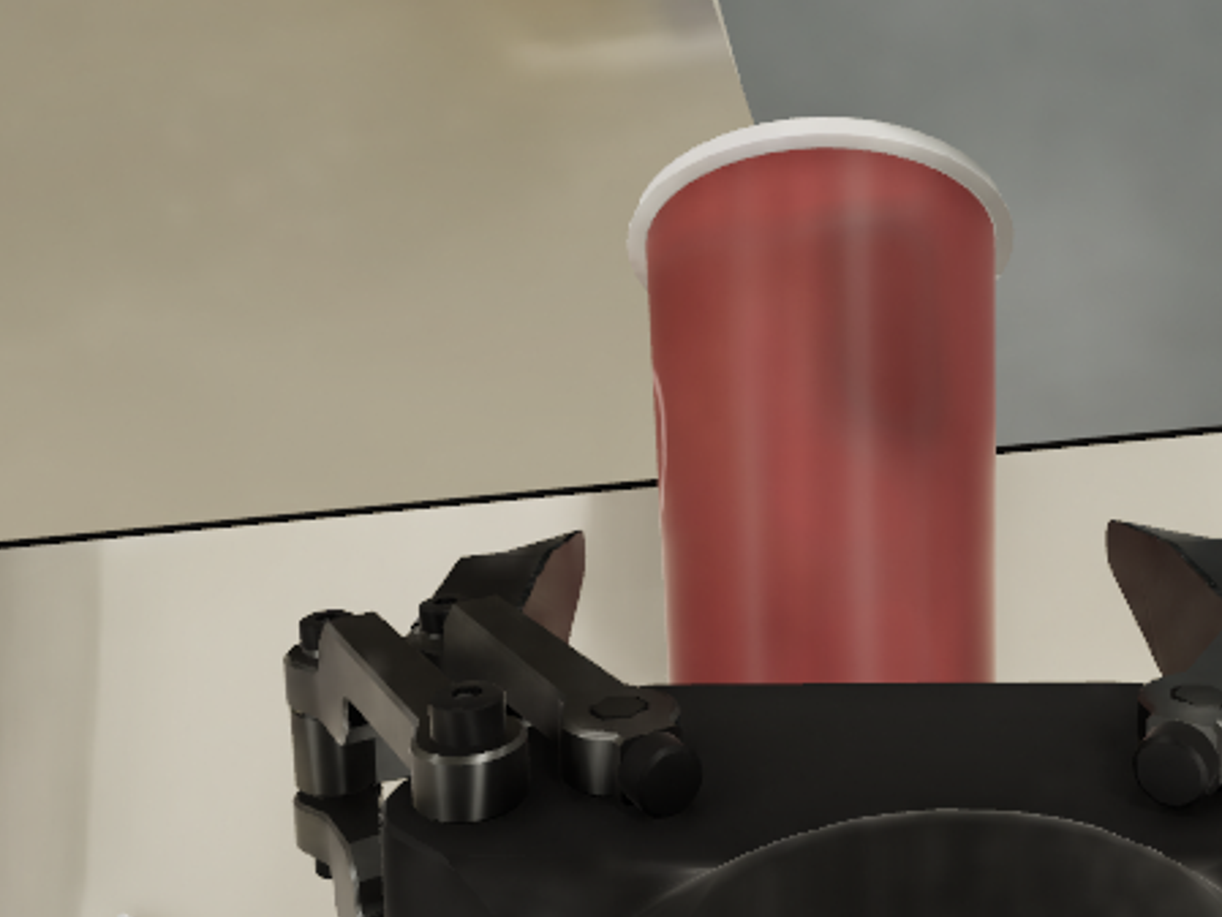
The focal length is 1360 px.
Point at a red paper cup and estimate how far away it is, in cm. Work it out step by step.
Pixel: (779, 382)
Opposite edges: (653, 414), (995, 414)
Apparent size = 995 − 653 = 342 px
Real size ≈ 7.1 cm
Distance = focal length × real size / apparent size = 1360 × 7.1 / 342 = 28.2 cm
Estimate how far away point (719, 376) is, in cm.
27.2
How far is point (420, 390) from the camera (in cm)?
67.5
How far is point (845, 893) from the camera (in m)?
0.083
